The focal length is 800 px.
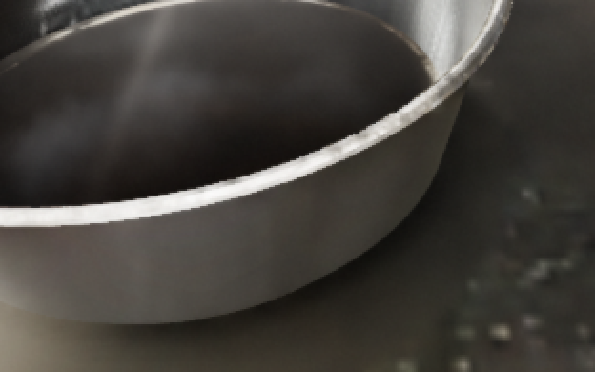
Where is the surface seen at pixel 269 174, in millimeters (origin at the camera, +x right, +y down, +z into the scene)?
(-6, -3, 182)

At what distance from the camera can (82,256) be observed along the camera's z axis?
0.655ft

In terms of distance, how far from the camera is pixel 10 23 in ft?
1.110

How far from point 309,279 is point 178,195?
0.067 m

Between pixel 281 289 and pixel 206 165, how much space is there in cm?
5.6

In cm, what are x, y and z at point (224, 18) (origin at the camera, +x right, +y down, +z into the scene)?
(-3.2, -7.3, 34.2)

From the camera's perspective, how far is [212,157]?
0.267 meters

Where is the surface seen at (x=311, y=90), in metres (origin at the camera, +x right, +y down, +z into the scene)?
(0.005, -0.035, 0.291)

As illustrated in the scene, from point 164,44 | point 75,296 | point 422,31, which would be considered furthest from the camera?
point 164,44

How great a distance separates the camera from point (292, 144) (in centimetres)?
26.8

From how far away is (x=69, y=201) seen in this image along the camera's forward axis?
10.13 inches

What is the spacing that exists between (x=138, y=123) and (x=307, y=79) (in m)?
0.065

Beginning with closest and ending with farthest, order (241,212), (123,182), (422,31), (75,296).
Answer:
1. (241,212)
2. (75,296)
3. (123,182)
4. (422,31)

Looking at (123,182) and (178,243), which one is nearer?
(178,243)

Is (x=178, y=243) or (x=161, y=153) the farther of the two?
(x=161, y=153)

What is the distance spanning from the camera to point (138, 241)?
0.194 meters

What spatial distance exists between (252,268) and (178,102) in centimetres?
10.2

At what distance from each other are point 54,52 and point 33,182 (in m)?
0.091

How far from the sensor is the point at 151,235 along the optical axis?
19.3 centimetres

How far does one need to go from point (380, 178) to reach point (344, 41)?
0.115m

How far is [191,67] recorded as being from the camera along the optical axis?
0.314m

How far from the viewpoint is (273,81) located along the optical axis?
0.299 m

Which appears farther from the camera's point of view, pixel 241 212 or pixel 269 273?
pixel 269 273
